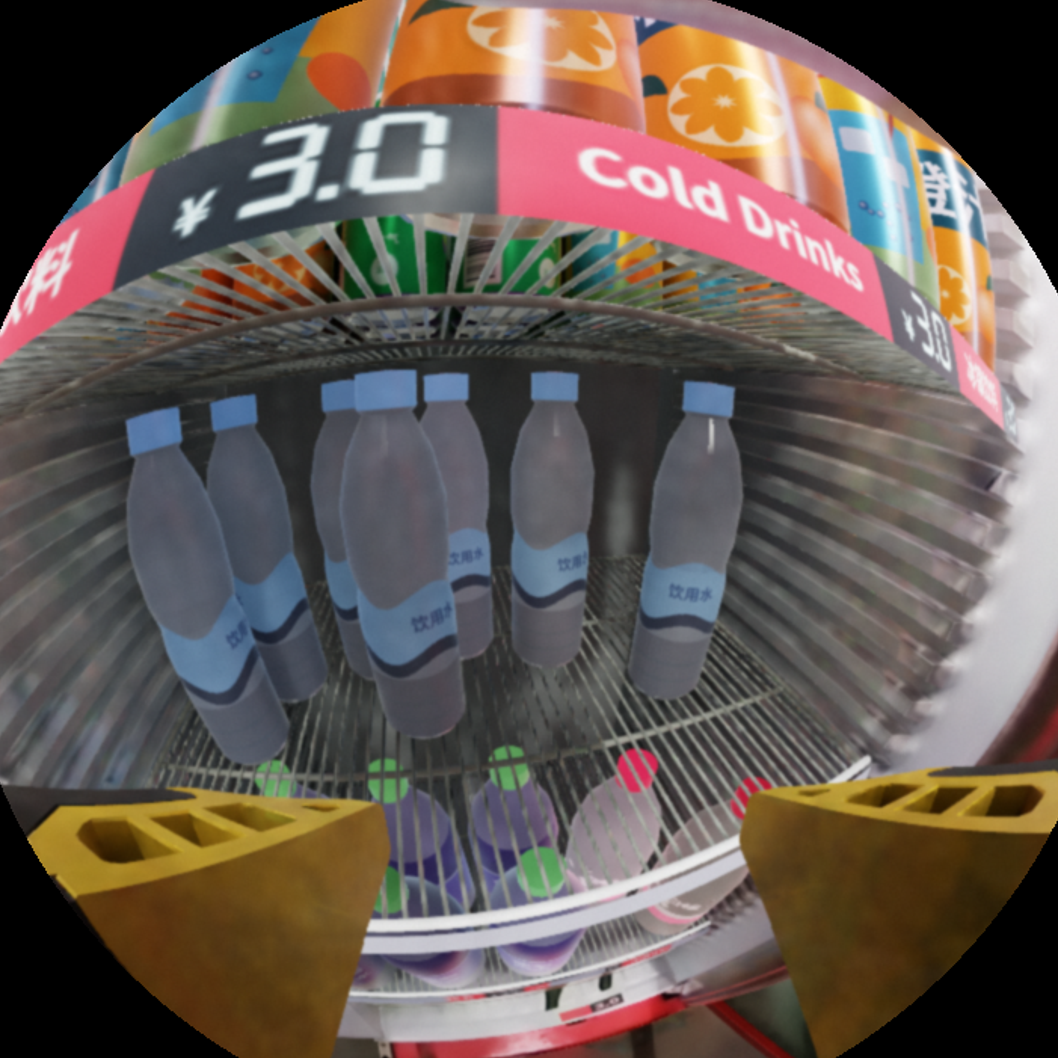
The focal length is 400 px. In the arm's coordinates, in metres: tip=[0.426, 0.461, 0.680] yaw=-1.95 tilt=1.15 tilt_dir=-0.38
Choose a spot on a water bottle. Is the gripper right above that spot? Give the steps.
Water bottle: pixel (168, 566)
Where the gripper would land: (532, 1004)
Offset right in the picture ≈ -0.177 m
Offset up in the picture ≈ 0.082 m
Picture right, in the arm's axes = (cos(yaw), sin(yaw)) = (cos(-1.95), sin(-1.95)) = (-0.370, -0.929)
Picture up, in the arm's axes = (-sin(yaw), cos(yaw)) = (0.929, -0.370)
Move = offset right × picture right + offset up × picture up = -0.177 × (-0.370, -0.929) + 0.082 × (0.929, -0.370) = (0.142, 0.134) m
Target = tip + move = (0.426, 0.461) + (0.142, 0.134) = (0.568, 0.595) m
Distance to move = √(0.142² + 0.134²) = 0.195 m
Lined up (within 0.02 m)? 0.195 ≥ 0.02, so no
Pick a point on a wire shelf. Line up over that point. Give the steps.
Wire shelf: pixel (405, 775)
Where the gripper would land: (532, 1004)
Offset right in the picture ≈ -0.083 m
Offset up in the picture ≈ 0.104 m
Picture right, in the arm's axes = (cos(yaw), sin(yaw)) = (cos(-1.95), sin(-1.95)) = (-0.370, -0.929)
Picture up, in the arm's axes = (-sin(yaw), cos(yaw)) = (0.929, -0.370)
Move = offset right × picture right + offset up × picture up = -0.083 × (-0.370, -0.929) + 0.104 × (0.929, -0.370) = (0.127, 0.039) m
Target = tip + move = (0.426, 0.461) + (0.127, 0.039) = (0.553, 0.500) m
Distance to move = √(0.127² + 0.039²) = 0.133 m
Lined up before moving (within 0.02 m)? 0.133 ≥ 0.02, so no
